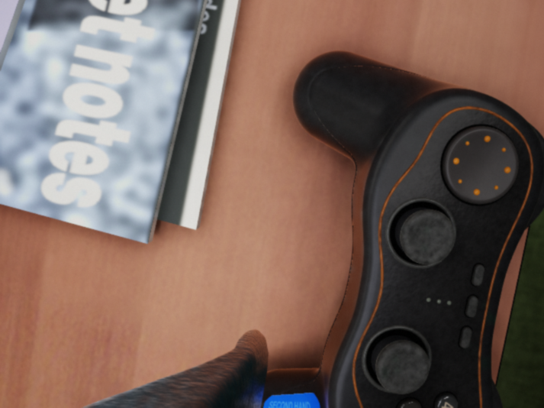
how far ahead along the gripper direction is the black gamepad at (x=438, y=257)
(in centimeters)
Around 4.1 centimeters to go.
How far forward is the magazine at (x=210, y=52), measured from the fingertips along where the gripper points in centimeters?
8.6 centimeters forward.
Would you need to slide right to line up with the magazine at (x=210, y=52)?
nope
The gripper needs to line up with the black gamepad; what side-to-side move does that take in centimeters?
It's 0.5 centimeters right.
Determine the lateral and vertical displacement of the end effector required to align it with the point at (x=290, y=42) in the gripper frame. (in centimeters)
4.5 centimeters left and 10.0 centimeters up in the gripper frame.
In image terms, is the point at (x=87, y=71) left of the end effector?
yep
